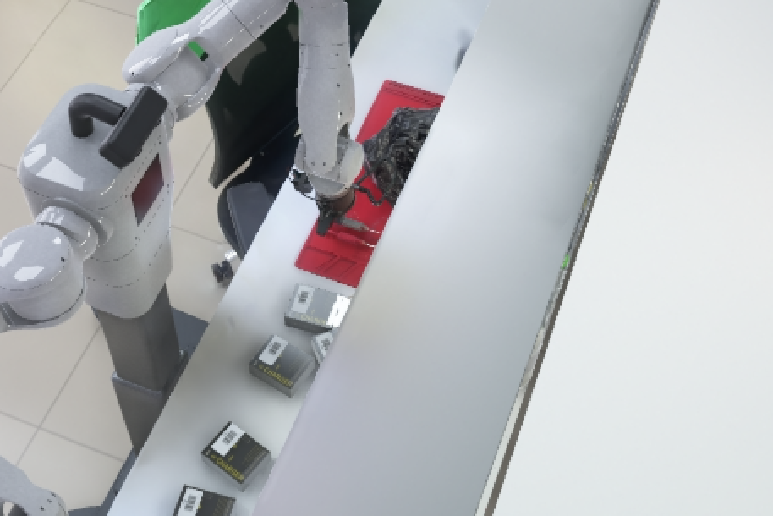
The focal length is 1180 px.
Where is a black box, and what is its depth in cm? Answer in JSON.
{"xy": [232, 461], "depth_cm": 193.8}
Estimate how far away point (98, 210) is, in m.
1.70
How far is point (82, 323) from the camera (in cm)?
309.4
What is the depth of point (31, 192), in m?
1.72
